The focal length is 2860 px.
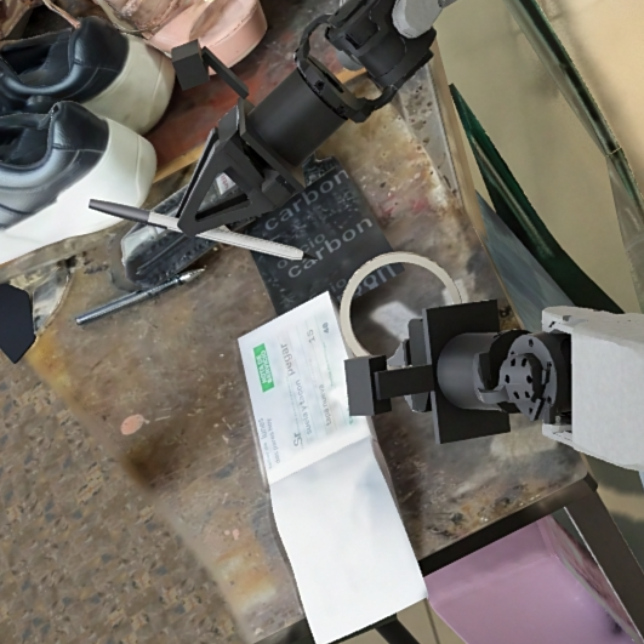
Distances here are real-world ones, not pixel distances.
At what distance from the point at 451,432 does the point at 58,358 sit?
0.535m

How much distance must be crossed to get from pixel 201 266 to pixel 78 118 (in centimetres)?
17.2

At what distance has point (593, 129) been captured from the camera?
3.403 metres

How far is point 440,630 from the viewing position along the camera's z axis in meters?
3.629

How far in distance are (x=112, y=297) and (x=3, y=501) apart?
8.46 inches

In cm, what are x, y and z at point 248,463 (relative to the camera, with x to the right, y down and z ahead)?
(-6.2, 11.9, 239.0)

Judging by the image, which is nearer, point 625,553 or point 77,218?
point 625,553

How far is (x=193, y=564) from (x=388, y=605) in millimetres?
197

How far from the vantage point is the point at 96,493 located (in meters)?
2.451

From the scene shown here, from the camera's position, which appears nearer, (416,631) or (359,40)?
(359,40)

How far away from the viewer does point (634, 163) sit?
12.847ft

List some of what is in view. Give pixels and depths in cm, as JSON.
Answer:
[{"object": "open white receipt book", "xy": [351, 593], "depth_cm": 226.1}, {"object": "flat black slab", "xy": [11, 317], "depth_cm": 261.8}, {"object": "brown sandals", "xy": [5, 5], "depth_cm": 272.5}, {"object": "white pen", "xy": [246, 241], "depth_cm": 224.5}]

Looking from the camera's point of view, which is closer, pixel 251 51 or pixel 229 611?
pixel 229 611

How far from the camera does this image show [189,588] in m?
2.344

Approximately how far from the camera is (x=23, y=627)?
240.4 cm

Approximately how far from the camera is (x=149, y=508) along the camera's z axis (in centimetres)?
241.3

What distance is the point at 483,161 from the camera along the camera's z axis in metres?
2.716

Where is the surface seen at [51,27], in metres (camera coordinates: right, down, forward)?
(-0.264, -0.287, 2.784)
